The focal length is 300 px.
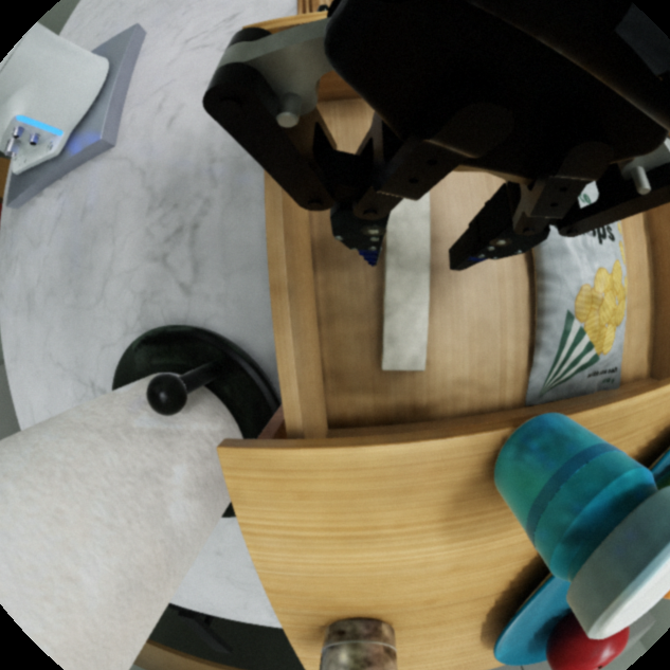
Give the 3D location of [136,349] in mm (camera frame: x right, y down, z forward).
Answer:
(-196, 15, 254)

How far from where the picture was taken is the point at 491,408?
0.676 ft

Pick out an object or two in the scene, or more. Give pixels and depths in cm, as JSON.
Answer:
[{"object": "black roll holder", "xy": [252, 394], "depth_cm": 25.1}, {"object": "white bar", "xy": [413, 288], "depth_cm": 18.9}]

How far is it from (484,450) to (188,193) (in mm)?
303

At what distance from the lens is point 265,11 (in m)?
0.207

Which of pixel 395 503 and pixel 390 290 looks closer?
pixel 395 503

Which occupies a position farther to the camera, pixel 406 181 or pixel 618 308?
pixel 618 308

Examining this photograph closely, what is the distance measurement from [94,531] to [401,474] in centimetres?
14.0

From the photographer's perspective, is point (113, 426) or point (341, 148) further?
point (341, 148)

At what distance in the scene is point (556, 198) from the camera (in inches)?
2.40

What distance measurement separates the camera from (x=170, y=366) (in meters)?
0.255

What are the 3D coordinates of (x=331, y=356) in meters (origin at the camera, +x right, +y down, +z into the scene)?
(-0.002, 0.015, 0.211)

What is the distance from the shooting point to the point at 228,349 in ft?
0.808

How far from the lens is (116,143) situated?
242 millimetres

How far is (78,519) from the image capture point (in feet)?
0.266

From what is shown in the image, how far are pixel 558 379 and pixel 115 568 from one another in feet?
0.989

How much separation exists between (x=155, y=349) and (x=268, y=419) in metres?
0.129

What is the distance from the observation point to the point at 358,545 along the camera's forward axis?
0.371ft
